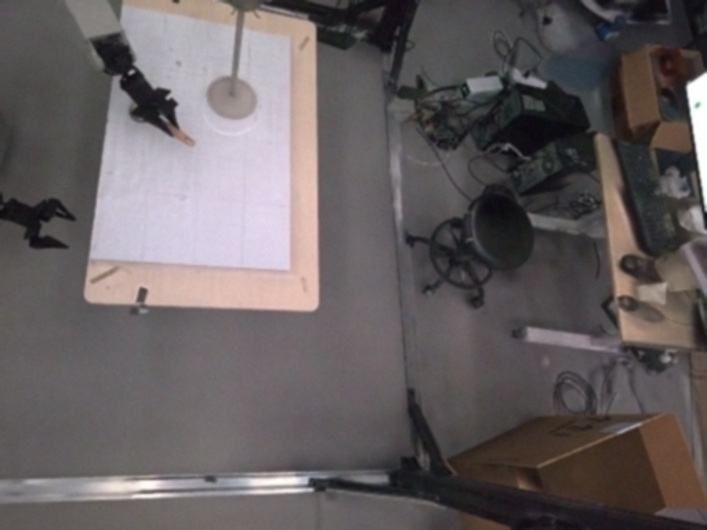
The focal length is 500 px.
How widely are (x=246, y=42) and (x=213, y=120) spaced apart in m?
0.308

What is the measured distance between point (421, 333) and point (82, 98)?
1685mm

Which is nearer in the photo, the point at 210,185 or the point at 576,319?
the point at 210,185

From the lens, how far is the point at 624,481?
5.333 feet

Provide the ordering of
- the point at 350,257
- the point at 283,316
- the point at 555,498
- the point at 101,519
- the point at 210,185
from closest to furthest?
1. the point at 555,498
2. the point at 210,185
3. the point at 101,519
4. the point at 283,316
5. the point at 350,257

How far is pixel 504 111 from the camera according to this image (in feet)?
7.655

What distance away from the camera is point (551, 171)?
7.484 feet

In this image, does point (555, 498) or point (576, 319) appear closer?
point (555, 498)

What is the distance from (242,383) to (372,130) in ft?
4.239

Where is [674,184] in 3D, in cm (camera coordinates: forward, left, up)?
(190.2, -123.0, 30.9)

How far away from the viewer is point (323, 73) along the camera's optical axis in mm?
2365

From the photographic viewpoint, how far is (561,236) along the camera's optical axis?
8.258 ft

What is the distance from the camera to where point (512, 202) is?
193.5cm

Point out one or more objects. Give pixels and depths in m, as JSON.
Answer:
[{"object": "utensil stand", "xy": [234, 105], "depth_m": 1.456}]

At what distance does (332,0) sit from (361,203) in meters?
1.105

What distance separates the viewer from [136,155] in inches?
52.88

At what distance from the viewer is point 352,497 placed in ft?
6.105

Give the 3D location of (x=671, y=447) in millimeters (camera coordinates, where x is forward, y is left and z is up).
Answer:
(1628, -1044, -600)
